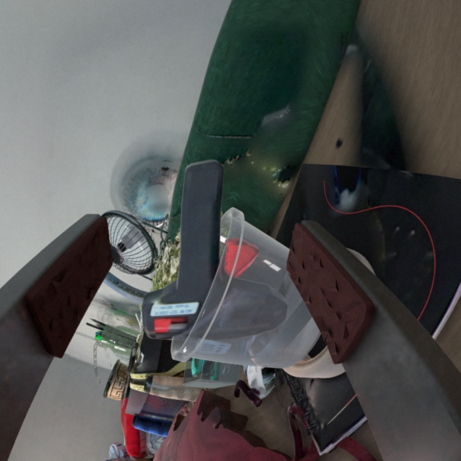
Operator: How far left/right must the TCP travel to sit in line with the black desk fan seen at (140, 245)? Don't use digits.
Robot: Left: eleven centimetres.
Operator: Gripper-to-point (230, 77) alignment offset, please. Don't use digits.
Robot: Right: three centimetres and up: ten centimetres.
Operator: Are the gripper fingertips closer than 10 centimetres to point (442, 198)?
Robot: No.
